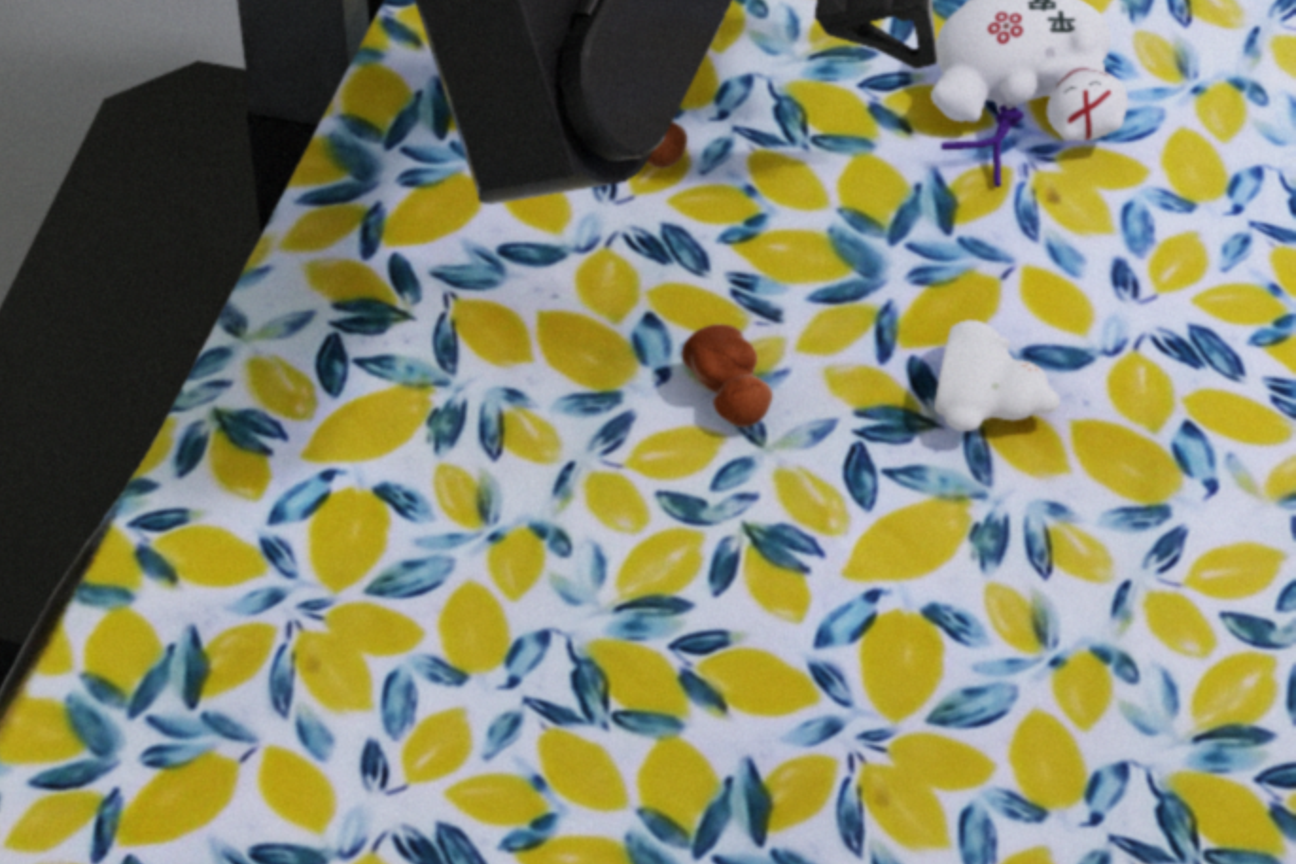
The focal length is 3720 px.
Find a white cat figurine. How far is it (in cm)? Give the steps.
Location: (979, 48)
Edges: (942, 112), (1110, 31)
Span in pixels = √((1110 - 942)² + (112 - 31)²) = 187 px
Physical span ≈ 11.7 cm
Distance from the camera = focal length × physical span / span in pixels = 3720 × 11.7 / 187 = 232.7 cm
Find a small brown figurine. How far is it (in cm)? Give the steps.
Location: (712, 352)
Edges: (701, 328), (761, 419)
Span in pixels = √((761 - 701)² + (419 - 328)²) = 109 px
Physical span ≈ 6.4 cm
Distance from the camera = focal length × physical span / span in pixels = 3720 × 6.4 / 109 = 218.4 cm
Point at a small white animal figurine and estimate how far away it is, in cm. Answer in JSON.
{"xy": [1018, 386], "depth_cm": 213.1}
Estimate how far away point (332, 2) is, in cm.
245.6
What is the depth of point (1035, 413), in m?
2.13
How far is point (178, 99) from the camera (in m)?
3.07
